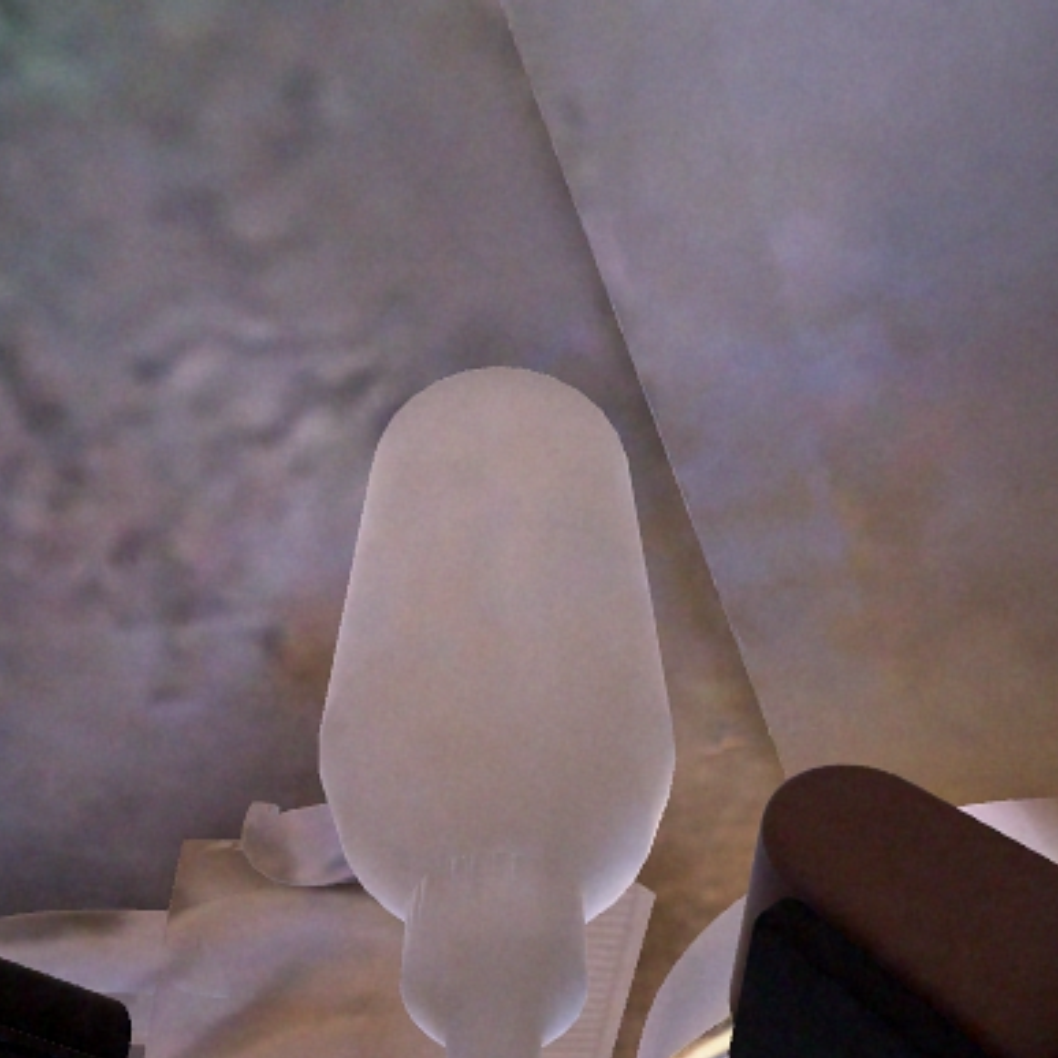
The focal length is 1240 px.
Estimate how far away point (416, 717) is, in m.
0.113
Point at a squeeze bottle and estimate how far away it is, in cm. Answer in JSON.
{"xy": [548, 652], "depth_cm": 11.6}
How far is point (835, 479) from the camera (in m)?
0.175
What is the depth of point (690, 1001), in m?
0.190
